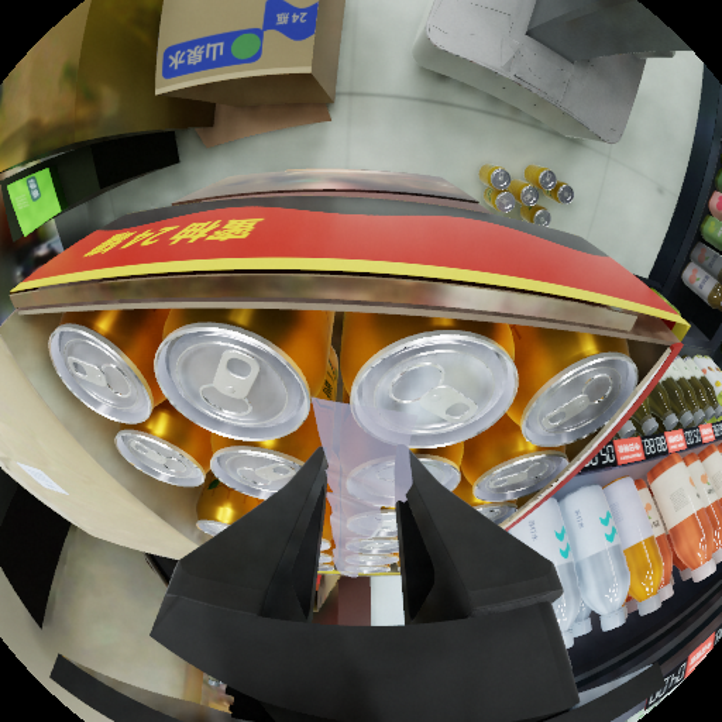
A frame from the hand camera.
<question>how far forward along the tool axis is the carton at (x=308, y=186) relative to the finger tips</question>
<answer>246 mm</answer>
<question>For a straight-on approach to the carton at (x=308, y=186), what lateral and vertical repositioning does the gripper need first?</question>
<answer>Left 56 mm and up 120 mm</answer>
